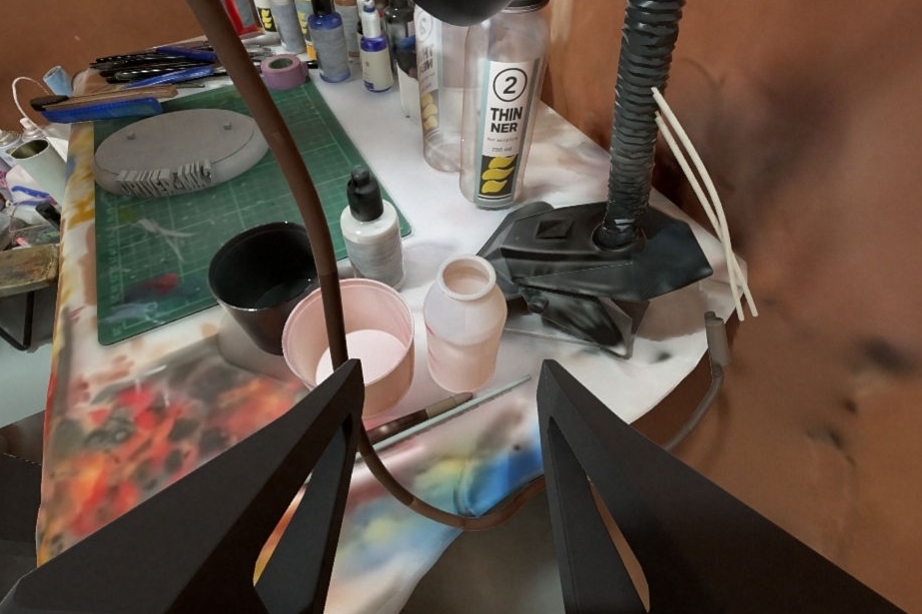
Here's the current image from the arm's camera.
Query: Before grasping the clear bottle at pixel (503,85), does the gripper need to go left? True or false?
Result: false
Query: Give the along-axis distance from the fingertip plane to the clear bottle at pixel (503,85). Tell me briefly.
Result: 193 mm forward.
Query: How far are you from the blue paint bottle at pixel (323,45)? Measure from the fingertips. Tell me briefly.
Result: About 429 mm straight-line.
Query: How far must the end effector move forward until its tips are level with the black desk lamp at pixel (604,252)? Tell me briefly.
Result: 105 mm.
Query: Distance from the jaw tips to the small plastic bottle at pixel (478,313) along the approach axis? Tell me briefly.
Result: Close to 63 mm.
Query: How far is the point at (237,123) from where the picture was taken? Tell me briefly.
Result: Close to 375 mm.
Query: With 300 mm more along my pointing direction, would I still be short of the point at (546,239)? True or false?
Result: false
